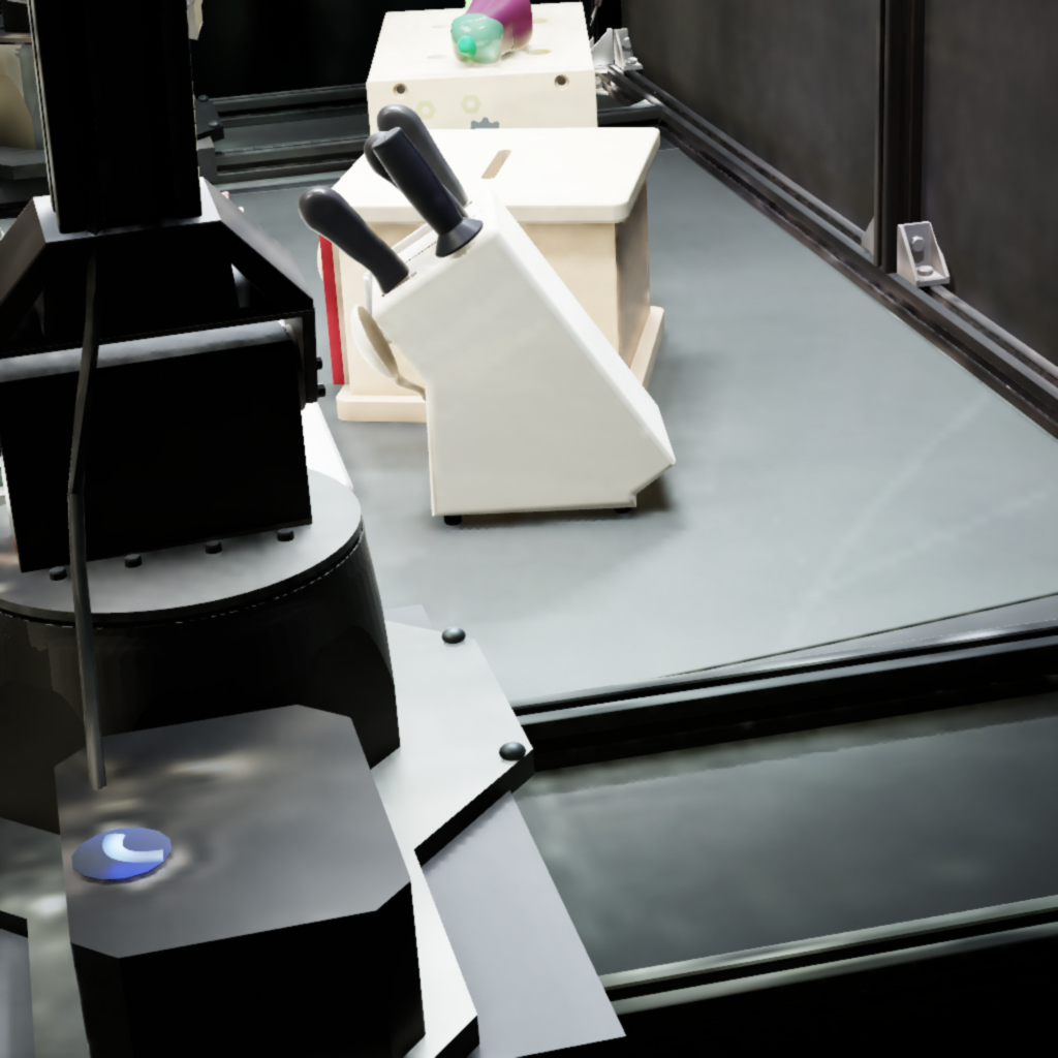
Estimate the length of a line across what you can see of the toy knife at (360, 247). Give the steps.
Physical span ≈ 5.6 cm
Edge pixels: (304, 191), (399, 286)
Span in pixels = √((399 - 304)² + (286 - 191)²) = 134 px
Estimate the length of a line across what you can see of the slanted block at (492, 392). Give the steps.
Physical span ≈ 12.7 cm
Edge pixels: (407, 280), (582, 509)
Span in pixels = √((582 - 407)² + (509 - 280)²) = 288 px
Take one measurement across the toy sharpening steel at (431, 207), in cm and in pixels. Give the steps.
Physical span ≈ 5.6 cm
Edge pixels: (374, 142), (465, 245)
Span in pixels = √((465 - 374)² + (245 - 142)²) = 137 px
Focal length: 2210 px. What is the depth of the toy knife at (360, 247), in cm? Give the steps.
Depth = focal length · physical span / span in pixels = 2210 · 5.6 / 134 = 92.4 cm
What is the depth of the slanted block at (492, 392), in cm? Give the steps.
Depth = focal length · physical span / span in pixels = 2210 · 12.7 / 288 = 97.5 cm
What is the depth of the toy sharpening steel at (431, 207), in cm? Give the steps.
Depth = focal length · physical span / span in pixels = 2210 · 5.6 / 137 = 90.3 cm
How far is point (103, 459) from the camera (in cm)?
64.7
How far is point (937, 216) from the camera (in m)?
1.19
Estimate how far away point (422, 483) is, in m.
1.02
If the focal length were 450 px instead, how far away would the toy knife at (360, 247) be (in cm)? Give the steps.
Depth = focal length · physical span / span in pixels = 450 · 5.6 / 134 = 18.8 cm
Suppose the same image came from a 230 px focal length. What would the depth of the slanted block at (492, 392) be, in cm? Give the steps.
Depth = focal length · physical span / span in pixels = 230 · 12.7 / 288 = 10.1 cm
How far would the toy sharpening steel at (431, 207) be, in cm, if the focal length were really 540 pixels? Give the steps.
Depth = focal length · physical span / span in pixels = 540 · 5.6 / 137 = 22.1 cm
